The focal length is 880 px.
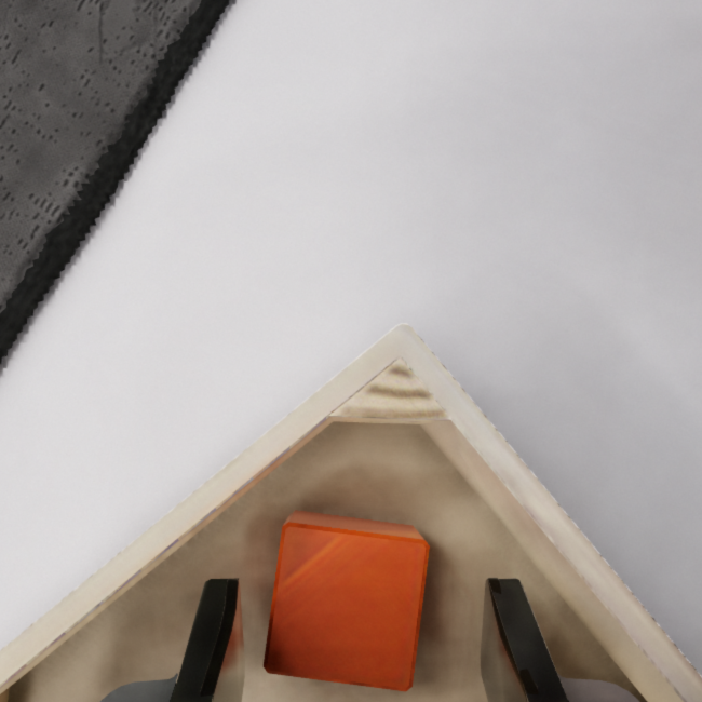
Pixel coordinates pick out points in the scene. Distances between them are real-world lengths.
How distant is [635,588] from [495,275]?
0.255ft

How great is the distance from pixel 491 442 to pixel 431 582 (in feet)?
0.215

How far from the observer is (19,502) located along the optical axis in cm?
20.0

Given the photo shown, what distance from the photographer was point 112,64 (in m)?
0.205

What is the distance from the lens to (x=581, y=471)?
0.663 ft

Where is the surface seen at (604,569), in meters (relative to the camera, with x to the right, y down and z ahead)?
(0.040, 0.035, 0.139)

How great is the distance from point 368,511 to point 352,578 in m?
0.031

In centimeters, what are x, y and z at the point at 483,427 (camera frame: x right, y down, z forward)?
(2.1, 1.2, 14.1)

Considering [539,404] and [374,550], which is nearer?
[374,550]

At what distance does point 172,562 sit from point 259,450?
0.068 meters

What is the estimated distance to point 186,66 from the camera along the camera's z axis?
0.207m

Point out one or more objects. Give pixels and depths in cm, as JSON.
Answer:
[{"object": "red block", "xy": [345, 635], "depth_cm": 16.6}]

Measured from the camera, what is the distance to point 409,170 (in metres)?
0.208

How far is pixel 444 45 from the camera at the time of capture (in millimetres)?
211

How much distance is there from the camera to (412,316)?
205mm

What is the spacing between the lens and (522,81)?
21.1cm

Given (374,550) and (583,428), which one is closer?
(374,550)
